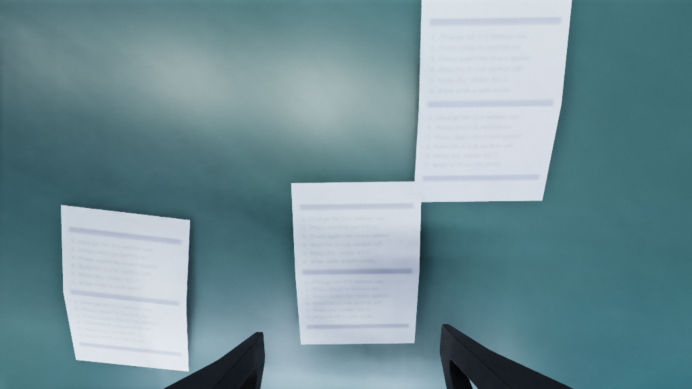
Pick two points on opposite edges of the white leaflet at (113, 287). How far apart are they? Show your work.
Physical span: about 5.8 cm
Edge pixels: (62, 287), (187, 288)
Span in pixels = sqrt((187 - 62)^2 + (288 - 287)^2) = 125 px
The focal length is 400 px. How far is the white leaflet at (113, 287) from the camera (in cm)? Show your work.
Distance from the camera = focal length * physical span / span in pixels = 400 * 5.8 / 125 = 18.6 cm
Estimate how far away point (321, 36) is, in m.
0.156
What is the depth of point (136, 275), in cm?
18.4
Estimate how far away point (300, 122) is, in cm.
16.7
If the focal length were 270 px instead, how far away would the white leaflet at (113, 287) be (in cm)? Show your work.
Distance from the camera = focal length * physical span / span in pixels = 270 * 5.8 / 125 = 12.5 cm
